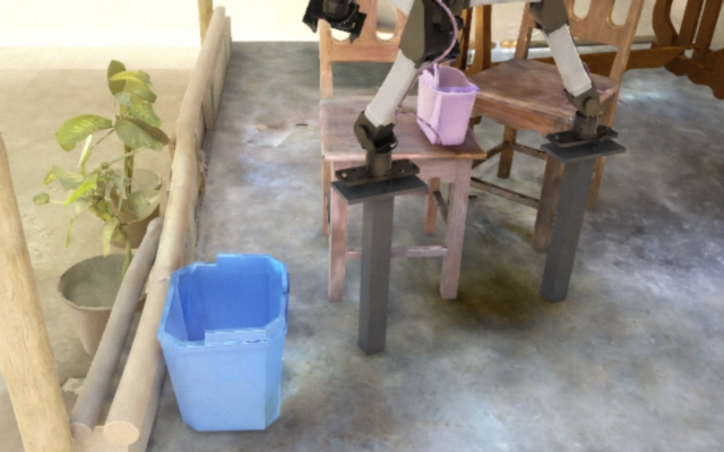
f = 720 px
**Are the camera and the blue plastic bin at pixel x=223, y=312 separated by more than 10 feet?**
no

**Are the camera and the point at x=410, y=41 separated by more than 10 feet?**
no

**Are the camera and the point at x=408, y=87 separated by more than 2.5 feet?**
yes

**Are the camera and the point at x=199, y=379 separated by more than 3.2 feet?**
yes

**Are the camera and the point at x=189, y=406 separated by more than 8 feet?**
no

**Are the camera and the point at x=427, y=215 separated by more than 10 feet?**
no

**Is it the point at x=98, y=397 or the point at x=525, y=27 that's farther from the camera?**
the point at x=525, y=27

**what's the real distance the point at x=525, y=27 to the blue plastic bin at pixel x=223, y=312**
5.0 feet

